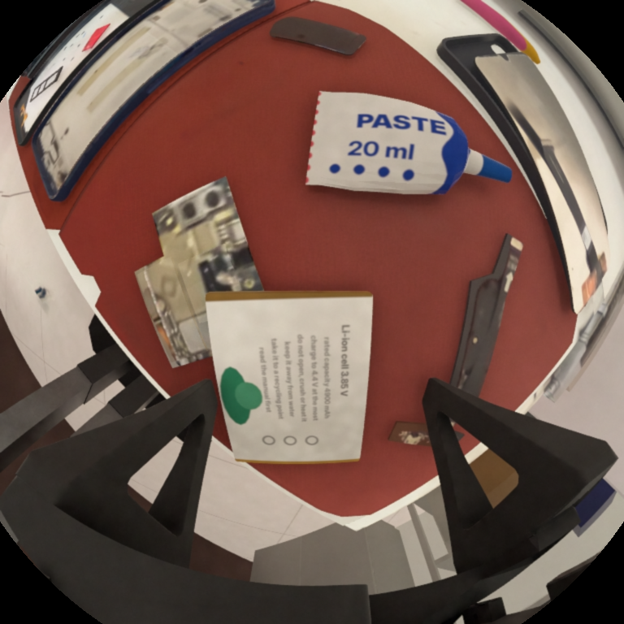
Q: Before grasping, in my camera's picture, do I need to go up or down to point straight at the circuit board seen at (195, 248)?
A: up
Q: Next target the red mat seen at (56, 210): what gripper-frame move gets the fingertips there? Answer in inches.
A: left by 6 in, then up by 3 in, then forward by 1 in
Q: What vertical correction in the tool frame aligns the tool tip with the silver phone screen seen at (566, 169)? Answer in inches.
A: up by 4 in
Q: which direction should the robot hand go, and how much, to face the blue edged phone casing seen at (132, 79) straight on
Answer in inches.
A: left by 4 in, then up by 6 in
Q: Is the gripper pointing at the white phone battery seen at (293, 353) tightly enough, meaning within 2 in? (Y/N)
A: Y
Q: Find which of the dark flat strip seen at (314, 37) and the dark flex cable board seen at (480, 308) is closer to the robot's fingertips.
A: the dark flex cable board
